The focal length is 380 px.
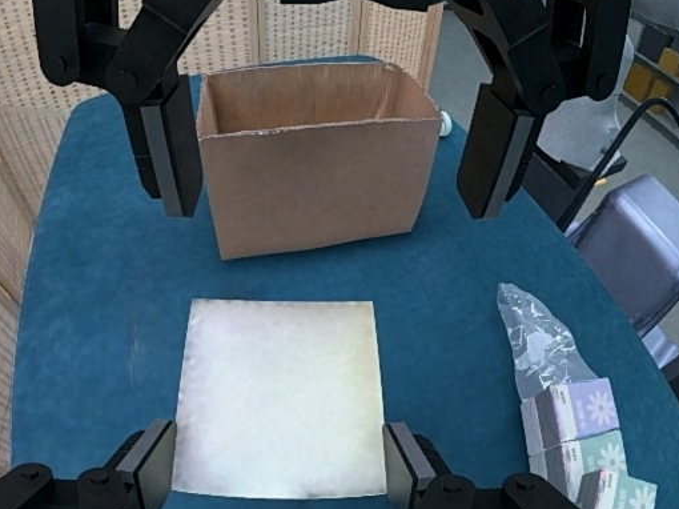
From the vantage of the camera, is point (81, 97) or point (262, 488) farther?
point (81, 97)

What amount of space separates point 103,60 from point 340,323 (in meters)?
0.121

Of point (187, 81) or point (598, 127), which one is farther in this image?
point (598, 127)

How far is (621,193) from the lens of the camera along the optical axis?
507 millimetres

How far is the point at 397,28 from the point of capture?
133.3 cm

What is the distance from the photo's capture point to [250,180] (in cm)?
32.4

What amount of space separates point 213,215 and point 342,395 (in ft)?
0.854

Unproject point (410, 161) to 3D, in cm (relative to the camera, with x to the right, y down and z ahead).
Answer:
(7.1, -8.9, 35.8)

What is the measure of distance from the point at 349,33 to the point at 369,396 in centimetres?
137.0

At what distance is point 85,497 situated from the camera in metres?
0.061

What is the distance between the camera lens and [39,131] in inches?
37.79

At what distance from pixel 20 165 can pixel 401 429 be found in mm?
1521

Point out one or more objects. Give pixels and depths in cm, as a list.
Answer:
- cardboard box (320, 191): 35.8 cm

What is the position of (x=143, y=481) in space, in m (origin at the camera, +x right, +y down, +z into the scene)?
(-0.050, 0.063, 0.080)

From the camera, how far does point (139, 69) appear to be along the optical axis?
2.64 inches

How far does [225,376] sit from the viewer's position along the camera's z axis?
129 millimetres

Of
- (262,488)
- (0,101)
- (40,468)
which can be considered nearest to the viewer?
(40,468)

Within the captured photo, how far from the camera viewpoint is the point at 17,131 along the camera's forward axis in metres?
0.912
